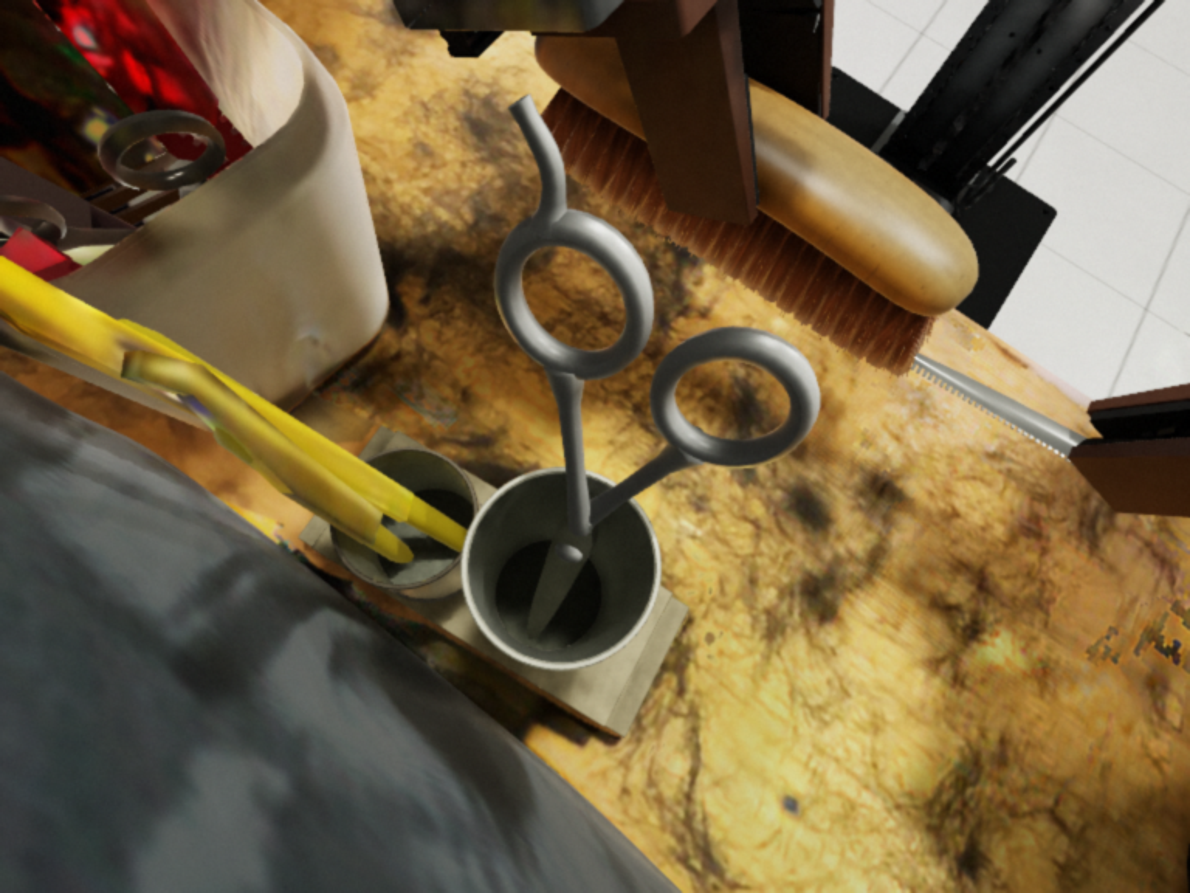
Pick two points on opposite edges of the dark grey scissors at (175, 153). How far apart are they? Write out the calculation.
Real size ≈ 2.4 cm
Edge pixels: (101, 136), (221, 164)
Apparent size = √((221 − 101)² + (164 − 136)²) = 123 px
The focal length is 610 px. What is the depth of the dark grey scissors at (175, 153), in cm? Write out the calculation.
Depth = focal length × real size ÷ apparent size = 610 × 2.4 ÷ 123 = 11.9 cm
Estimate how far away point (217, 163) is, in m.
0.130
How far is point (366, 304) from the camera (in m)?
0.215
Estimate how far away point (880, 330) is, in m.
0.184
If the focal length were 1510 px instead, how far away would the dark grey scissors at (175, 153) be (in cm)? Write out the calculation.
Depth = focal length × real size ÷ apparent size = 1510 × 2.4 ÷ 123 = 29.5 cm
